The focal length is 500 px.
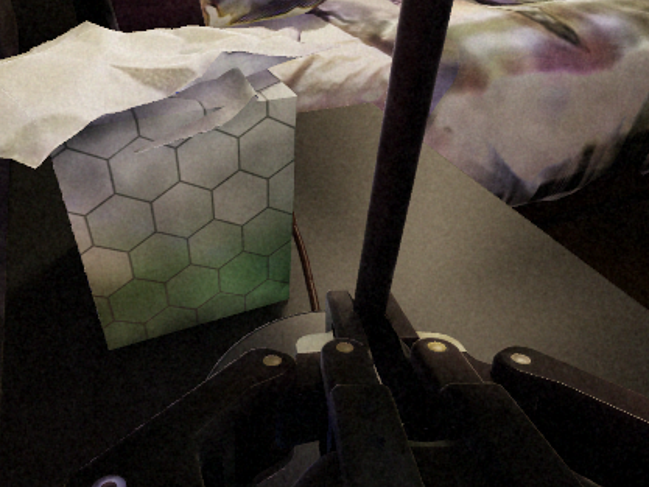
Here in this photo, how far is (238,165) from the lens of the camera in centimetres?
23.3

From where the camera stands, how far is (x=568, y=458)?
0.125 m

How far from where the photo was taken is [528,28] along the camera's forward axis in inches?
35.26

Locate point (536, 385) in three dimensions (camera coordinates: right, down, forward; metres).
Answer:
(0.046, 0.032, 0.118)

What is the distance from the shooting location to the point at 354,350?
125 mm

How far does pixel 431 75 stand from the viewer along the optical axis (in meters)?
0.105

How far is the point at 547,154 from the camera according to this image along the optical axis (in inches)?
38.29

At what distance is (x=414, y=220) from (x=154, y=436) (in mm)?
314

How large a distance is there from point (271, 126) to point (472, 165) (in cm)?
73.6

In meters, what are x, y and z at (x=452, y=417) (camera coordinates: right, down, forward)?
(0.024, 0.035, 0.102)

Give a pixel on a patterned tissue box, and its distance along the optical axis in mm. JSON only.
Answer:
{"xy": [161, 231], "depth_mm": 232}

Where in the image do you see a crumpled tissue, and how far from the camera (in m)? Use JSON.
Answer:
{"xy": [36, 89], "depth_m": 0.182}

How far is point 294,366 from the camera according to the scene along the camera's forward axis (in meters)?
0.117

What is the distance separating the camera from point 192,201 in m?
0.232
